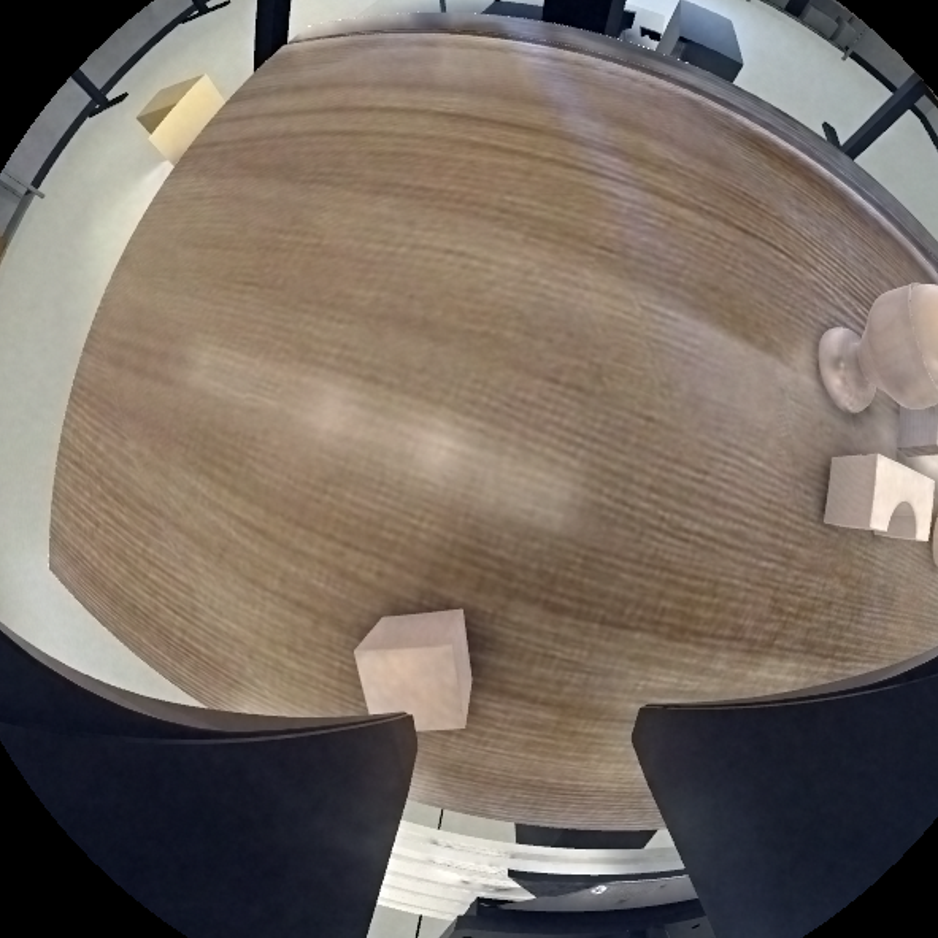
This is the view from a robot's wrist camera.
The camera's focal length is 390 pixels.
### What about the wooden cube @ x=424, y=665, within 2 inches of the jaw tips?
yes

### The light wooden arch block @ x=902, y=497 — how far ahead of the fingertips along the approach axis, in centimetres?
The light wooden arch block @ x=902, y=497: 3.6 centimetres.

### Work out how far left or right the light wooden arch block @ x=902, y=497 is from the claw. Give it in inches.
I'd say 6.5 inches to the right.

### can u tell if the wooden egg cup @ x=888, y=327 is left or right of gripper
The wooden egg cup @ x=888, y=327? right.

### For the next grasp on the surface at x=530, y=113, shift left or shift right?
For the surface at x=530, y=113, it's right.

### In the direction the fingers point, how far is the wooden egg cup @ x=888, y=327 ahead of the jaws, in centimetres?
It's 3.2 centimetres.

